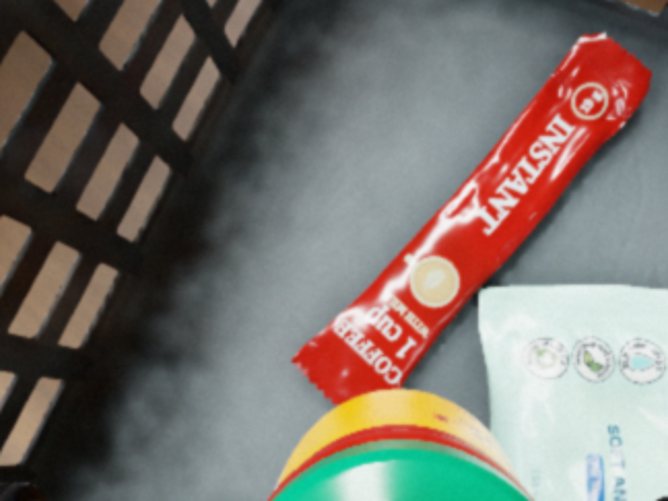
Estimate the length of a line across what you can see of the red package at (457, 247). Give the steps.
Physical size ≈ 15.4 cm
Opposite edges: (324, 397), (632, 53)
Size in pixels = √((632 − 324)² + (397 − 53)²) = 462 px
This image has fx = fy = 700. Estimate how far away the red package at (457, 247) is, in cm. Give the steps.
Depth = focal length × physical size ÷ size in pixels = 700 × 15.4 ÷ 462 = 23.3 cm
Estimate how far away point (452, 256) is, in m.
0.23
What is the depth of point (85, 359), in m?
0.21
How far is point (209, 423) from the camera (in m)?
0.23
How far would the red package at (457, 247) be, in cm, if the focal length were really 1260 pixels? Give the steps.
Depth = focal length × physical size ÷ size in pixels = 1260 × 15.4 ÷ 462 = 42.0 cm
